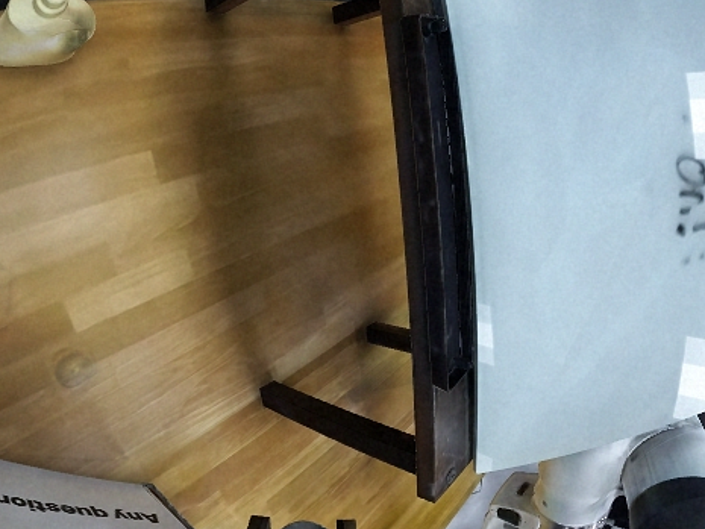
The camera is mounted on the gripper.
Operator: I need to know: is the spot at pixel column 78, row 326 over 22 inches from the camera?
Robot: No.
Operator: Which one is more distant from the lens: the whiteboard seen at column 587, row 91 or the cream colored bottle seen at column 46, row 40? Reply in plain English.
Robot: the whiteboard
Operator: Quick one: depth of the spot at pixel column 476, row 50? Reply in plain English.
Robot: Its depth is about 8.7 inches.
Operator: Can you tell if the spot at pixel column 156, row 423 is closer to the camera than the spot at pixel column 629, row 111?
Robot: No.
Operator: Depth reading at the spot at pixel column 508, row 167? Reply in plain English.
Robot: 9.5 inches or so.
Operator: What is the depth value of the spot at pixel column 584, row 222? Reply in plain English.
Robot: The depth is 9.9 inches.
